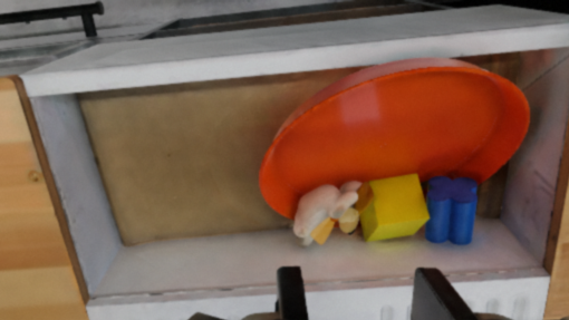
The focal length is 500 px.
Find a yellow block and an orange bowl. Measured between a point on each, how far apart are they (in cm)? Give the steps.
Yellow block: at (395, 202), depth ≈ 39.1 cm
Orange bowl: at (476, 112), depth ≈ 34.2 cm
Offset in the image plane ≈ 7.3 cm
Depth offset = 39.1 − 34.2 = 4.9 cm
Total distance = √(offset in the image plane² + depth offset²) = √(7.3² + 4.9²) = 8.8 cm
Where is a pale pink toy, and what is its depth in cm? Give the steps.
Pixel: (333, 209)
Opposite edges: (294, 220), (369, 206)
Size in the image = √((369 − 294)² + (220 − 206)²) = 76 px
Physical size ≈ 5.8 cm
Depth = focal length × physical size ÷ size in the image = 500 × 5.8 ÷ 76 = 38.2 cm
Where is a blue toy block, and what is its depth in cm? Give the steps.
Pixel: (450, 216)
Opposite edges: (449, 241), (452, 180)
Size in the image = √((452 − 449)² + (241 − 180)²) = 61 px
Physical size ≈ 4.8 cm
Depth = focal length × physical size ÷ size in the image = 500 × 4.8 ÷ 61 = 39.3 cm
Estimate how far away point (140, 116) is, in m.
0.390
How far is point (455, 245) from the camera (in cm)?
39.0
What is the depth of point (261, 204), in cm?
42.9
